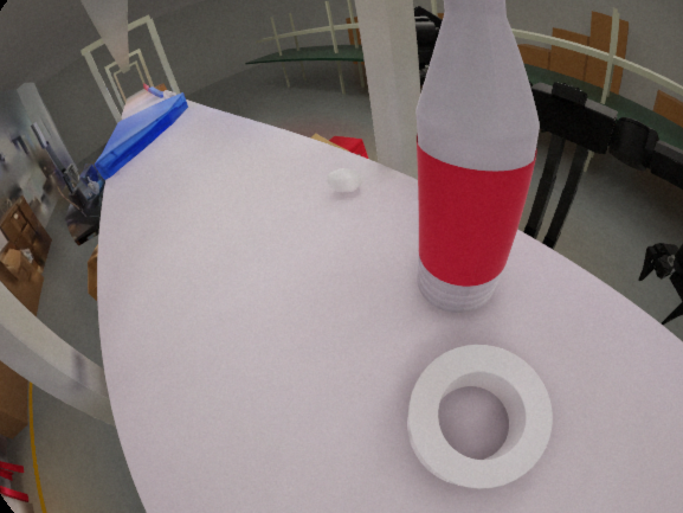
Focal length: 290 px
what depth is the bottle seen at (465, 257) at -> 15.4 centimeters
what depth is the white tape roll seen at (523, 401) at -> 12.2 centimeters
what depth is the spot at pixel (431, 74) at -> 10.8 centimeters
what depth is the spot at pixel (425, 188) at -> 14.4 centimeters
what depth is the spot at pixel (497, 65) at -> 8.7 centimeters
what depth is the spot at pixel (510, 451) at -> 10.6 centimeters
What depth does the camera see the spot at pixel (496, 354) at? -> 14.4 centimeters
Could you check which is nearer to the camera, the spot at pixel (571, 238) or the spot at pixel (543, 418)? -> the spot at pixel (543, 418)
